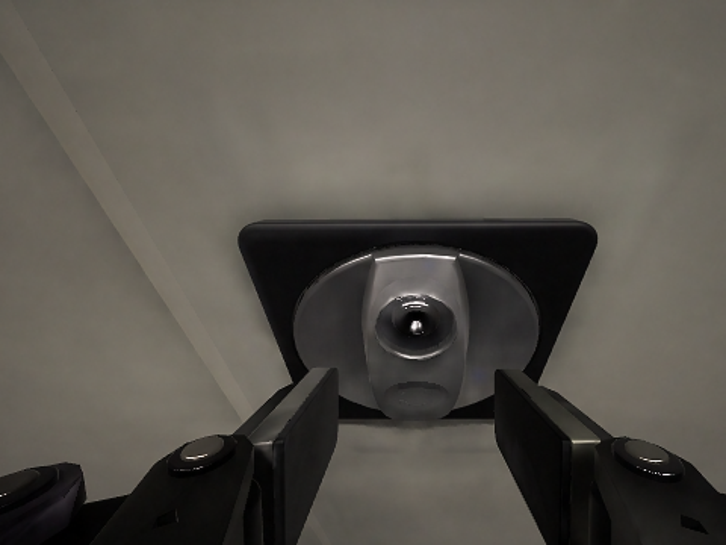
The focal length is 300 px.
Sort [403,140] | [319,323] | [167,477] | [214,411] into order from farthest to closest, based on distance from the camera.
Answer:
[214,411], [319,323], [403,140], [167,477]

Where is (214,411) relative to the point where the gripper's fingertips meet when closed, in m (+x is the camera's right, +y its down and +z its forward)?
(-0.107, 0.051, 0.121)

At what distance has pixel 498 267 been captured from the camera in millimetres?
70

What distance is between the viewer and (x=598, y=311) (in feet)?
0.260

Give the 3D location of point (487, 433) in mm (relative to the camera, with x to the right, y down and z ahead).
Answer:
(58, 73, 127)

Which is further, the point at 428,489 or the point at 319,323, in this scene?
the point at 428,489

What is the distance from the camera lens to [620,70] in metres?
0.047

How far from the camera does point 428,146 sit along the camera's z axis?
0.199ft

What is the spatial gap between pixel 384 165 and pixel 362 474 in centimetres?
16.6

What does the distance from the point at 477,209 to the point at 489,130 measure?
0.017 metres

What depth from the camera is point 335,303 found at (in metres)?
0.085

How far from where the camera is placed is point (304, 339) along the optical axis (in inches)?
3.71

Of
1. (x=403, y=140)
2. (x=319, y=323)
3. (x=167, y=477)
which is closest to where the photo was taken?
(x=167, y=477)

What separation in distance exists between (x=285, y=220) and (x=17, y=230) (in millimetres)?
129

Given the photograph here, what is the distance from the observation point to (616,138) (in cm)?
5.3

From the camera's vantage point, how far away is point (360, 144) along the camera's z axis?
6.3cm

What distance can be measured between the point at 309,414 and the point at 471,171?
6.1cm

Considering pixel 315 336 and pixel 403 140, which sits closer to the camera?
pixel 403 140

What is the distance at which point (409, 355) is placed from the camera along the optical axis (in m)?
0.075

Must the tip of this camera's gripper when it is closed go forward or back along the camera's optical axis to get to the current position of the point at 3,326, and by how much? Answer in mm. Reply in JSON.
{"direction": "forward", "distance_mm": 98}

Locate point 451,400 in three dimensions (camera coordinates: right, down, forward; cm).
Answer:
(2.8, 3.9, 8.8)

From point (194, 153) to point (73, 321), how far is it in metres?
0.152

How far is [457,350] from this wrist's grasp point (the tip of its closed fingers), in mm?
21

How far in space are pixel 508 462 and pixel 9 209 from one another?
188mm

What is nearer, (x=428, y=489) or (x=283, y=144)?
(x=283, y=144)

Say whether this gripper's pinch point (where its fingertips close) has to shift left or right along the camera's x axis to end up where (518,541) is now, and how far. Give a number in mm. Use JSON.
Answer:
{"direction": "right", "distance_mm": 109}

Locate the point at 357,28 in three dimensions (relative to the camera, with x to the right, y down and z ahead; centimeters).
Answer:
(0.0, -4.2, 5.2)
